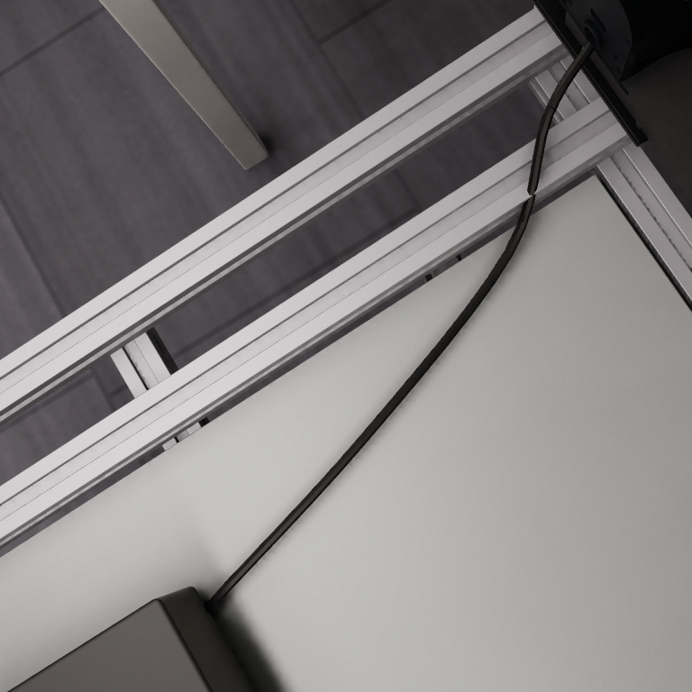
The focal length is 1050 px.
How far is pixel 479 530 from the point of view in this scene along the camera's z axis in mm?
656

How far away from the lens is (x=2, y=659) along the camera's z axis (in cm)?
69.3

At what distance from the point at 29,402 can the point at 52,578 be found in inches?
4.67

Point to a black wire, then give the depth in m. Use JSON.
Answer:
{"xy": [478, 299], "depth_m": 0.667}

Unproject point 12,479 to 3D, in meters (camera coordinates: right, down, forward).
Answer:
(-0.217, 0.087, 0.681)

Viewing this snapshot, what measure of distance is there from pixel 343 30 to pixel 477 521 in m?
0.977

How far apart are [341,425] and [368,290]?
9.0 centimetres

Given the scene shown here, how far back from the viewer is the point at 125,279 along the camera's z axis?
686 millimetres

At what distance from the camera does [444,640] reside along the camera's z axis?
2.137ft

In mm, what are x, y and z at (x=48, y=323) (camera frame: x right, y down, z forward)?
(-419, -32, 1475)

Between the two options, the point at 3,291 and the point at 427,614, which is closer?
the point at 427,614

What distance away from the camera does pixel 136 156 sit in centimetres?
148.5

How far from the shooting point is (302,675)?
662 mm

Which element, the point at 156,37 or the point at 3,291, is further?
the point at 3,291

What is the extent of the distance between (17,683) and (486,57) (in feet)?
1.668

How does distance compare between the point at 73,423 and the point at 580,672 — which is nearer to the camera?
the point at 580,672

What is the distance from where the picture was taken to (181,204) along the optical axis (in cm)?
146.6

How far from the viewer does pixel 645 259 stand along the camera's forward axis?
2.167 ft
